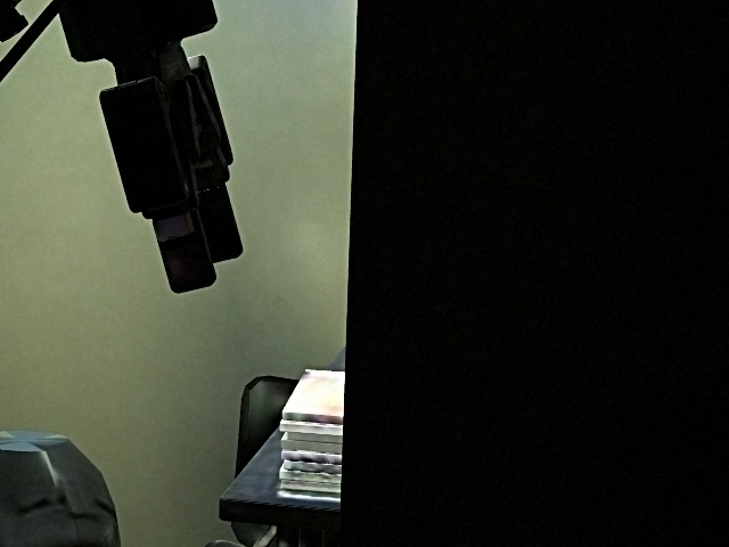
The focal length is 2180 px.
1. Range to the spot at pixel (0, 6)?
96.1 cm
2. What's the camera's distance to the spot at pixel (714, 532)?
63.8 cm
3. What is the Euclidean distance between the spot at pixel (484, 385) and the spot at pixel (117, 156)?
40.7 cm
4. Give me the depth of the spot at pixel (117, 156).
100.8 cm
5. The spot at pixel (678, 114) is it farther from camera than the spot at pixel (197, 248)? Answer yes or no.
no
